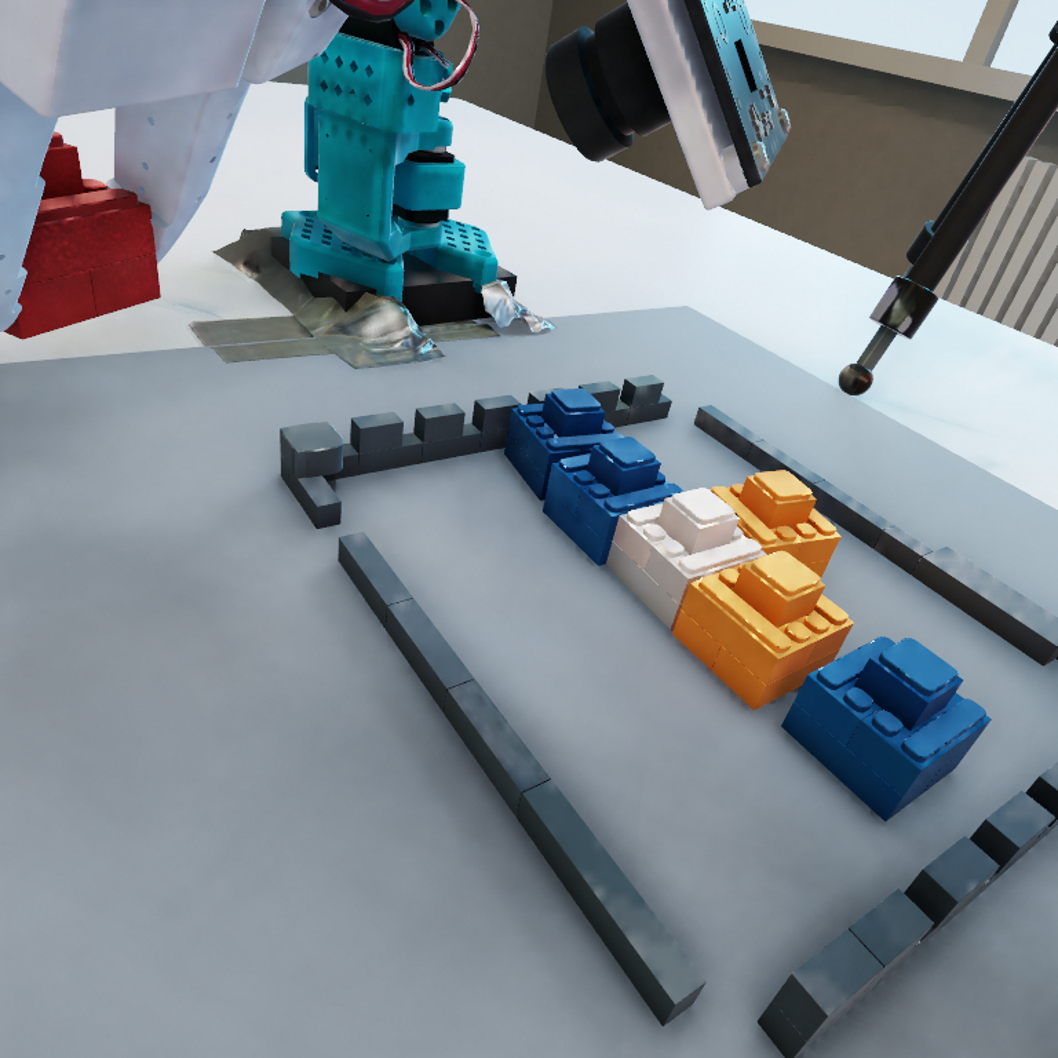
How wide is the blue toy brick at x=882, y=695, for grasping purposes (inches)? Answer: About 1.5 in
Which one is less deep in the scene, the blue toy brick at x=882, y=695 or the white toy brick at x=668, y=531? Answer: The blue toy brick
